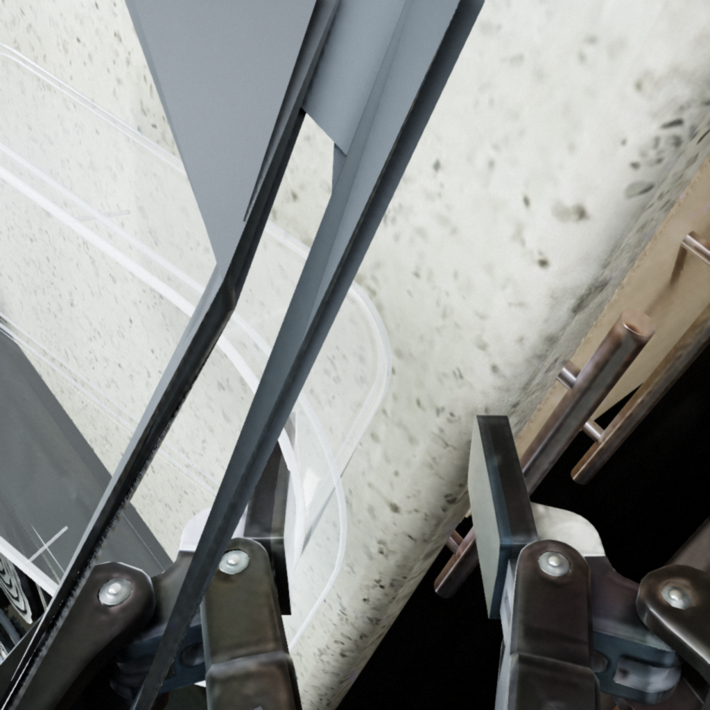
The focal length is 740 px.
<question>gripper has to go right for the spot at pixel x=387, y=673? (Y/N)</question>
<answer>Y</answer>
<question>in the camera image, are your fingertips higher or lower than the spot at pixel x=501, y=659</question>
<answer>higher</answer>
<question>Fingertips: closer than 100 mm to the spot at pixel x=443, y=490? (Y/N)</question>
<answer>Y</answer>
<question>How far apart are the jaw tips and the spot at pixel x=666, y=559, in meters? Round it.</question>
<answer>0.41</answer>
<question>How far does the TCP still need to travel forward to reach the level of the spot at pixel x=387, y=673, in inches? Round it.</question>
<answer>5</answer>
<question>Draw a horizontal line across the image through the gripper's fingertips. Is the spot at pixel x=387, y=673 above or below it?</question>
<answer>below</answer>
